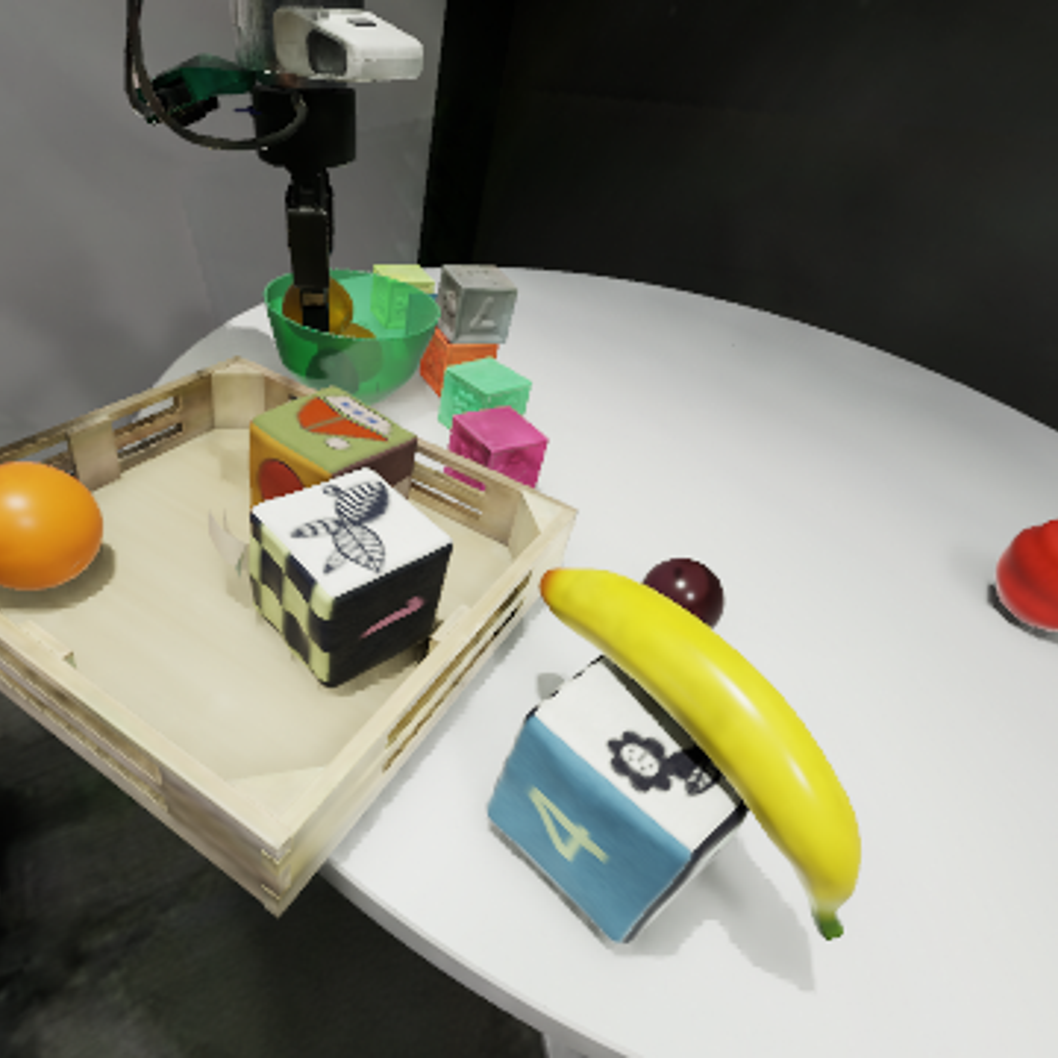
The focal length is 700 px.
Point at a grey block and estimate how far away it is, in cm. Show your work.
Position in the image: (492, 310)
Opposite edges: (476, 264), (476, 343)
Span in pixels = 343 − 264 = 79 px
Physical span ≈ 7.3 cm
Depth = focal length × physical span ÷ span in pixels = 700 × 7.3 ÷ 79 = 64.7 cm
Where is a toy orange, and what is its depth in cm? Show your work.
Position in the image: (7, 518)
Opposite edges: (26, 462), (26, 590)
Span in pixels = 590 − 462 = 128 px
Physical span ≈ 6.9 cm
Depth = focal length × physical span ÷ span in pixels = 700 × 6.9 ÷ 128 = 37.7 cm
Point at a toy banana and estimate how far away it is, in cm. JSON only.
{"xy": [609, 621], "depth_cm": 29.9}
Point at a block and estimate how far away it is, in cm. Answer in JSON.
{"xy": [603, 841], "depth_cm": 27.0}
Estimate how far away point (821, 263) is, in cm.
105.6
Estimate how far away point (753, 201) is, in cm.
112.1
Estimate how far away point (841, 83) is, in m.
0.976
